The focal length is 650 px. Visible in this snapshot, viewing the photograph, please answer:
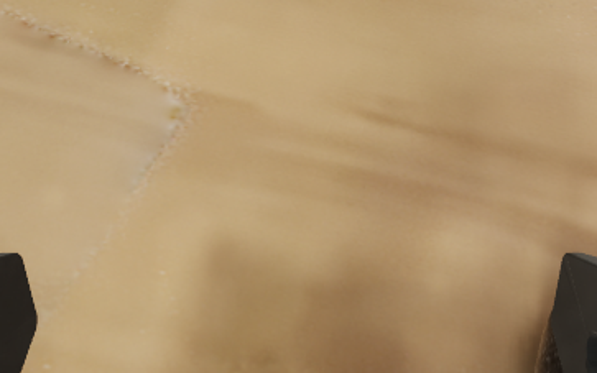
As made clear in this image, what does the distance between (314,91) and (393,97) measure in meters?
0.025

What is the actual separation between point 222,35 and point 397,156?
0.229 feet

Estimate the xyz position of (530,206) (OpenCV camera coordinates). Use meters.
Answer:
(0.068, 0.006, 0.186)

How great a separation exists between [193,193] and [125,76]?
0.046 metres

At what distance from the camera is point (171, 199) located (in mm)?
188

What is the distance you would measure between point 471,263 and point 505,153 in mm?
38

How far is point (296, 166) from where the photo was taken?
19.3cm

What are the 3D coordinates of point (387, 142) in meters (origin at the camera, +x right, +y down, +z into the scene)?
(0.027, -0.013, 0.196)

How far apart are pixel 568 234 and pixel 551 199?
0.037ft

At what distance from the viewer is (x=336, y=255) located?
18.0 cm

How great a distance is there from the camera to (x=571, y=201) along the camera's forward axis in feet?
0.612

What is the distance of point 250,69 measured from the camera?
0.682 ft

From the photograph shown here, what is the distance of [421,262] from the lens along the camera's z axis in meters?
0.179

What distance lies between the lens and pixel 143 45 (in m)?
0.213

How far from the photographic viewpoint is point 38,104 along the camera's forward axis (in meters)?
0.203

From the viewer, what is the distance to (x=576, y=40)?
212 mm

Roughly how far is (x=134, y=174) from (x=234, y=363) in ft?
0.207

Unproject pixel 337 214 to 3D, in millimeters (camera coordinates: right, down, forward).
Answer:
(12, 8, 186)
